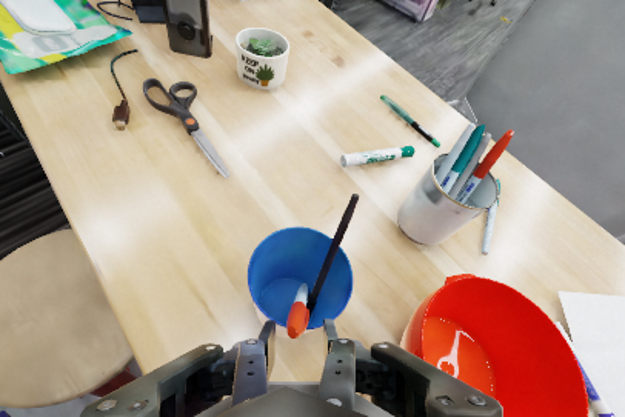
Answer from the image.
To get the tool pointing straight at the black pen at pixel x=324, y=274, which way do I go and by how much (centimeters)? Roughly is fine.
Answer:
right: 2 cm, up: 3 cm
Where is point x=481, y=360 relative to my fingertips, in my own frame (centimeters)? Roughly is fine.
Answer:
right: 18 cm, down: 7 cm, forward: 12 cm
How far forward, along the gripper's axis, is the black pen at pixel x=324, y=274 from the tips of the jaws (centimeters)? Roughly is fine.
Answer:
around 6 cm
Please report the distance between the lens and point x=94, y=223. Give it in centimeters. Roughly is fine.
Answer:
around 31 cm
gripper to point x=591, y=313: go left or go right?
Answer:
right
In order to align with point x=94, y=223, should the arm translate left or right?
Answer:
left
